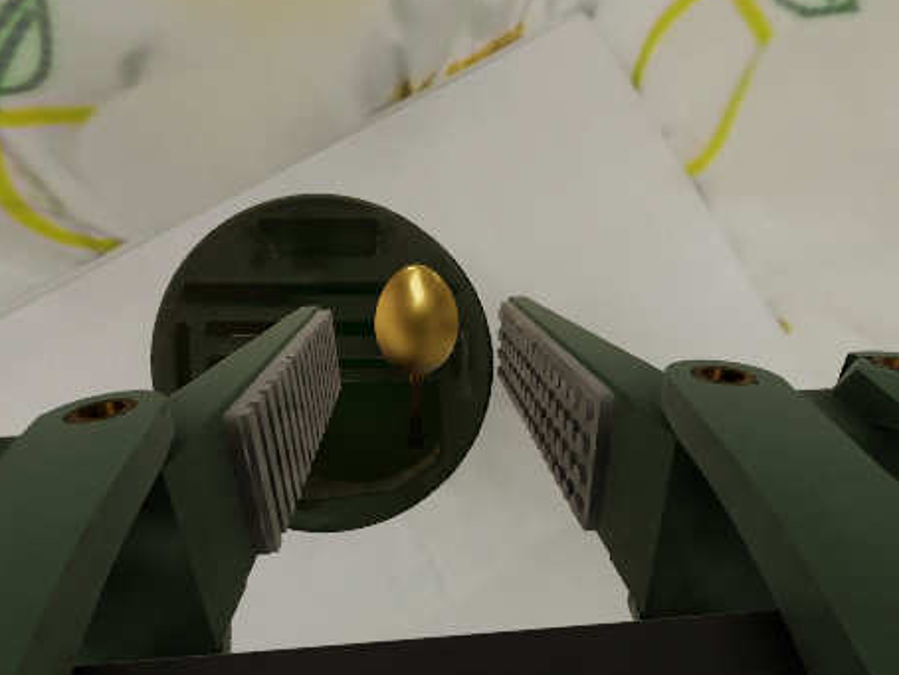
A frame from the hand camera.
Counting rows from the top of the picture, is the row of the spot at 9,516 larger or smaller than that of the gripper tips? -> The row number is larger for the spot at 9,516.
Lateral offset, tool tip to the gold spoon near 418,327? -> My estimate is 1 millimetre to the right.
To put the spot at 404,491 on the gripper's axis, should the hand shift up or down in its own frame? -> It's down in the gripper's frame.
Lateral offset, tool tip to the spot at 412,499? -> My estimate is 3 millimetres to the left.
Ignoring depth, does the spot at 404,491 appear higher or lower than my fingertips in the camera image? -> In the camera image, the spot at 404,491 appears lower than the fingertips.
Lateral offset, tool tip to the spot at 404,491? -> My estimate is 6 millimetres to the left.
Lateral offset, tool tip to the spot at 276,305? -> My estimate is 58 millimetres to the left.
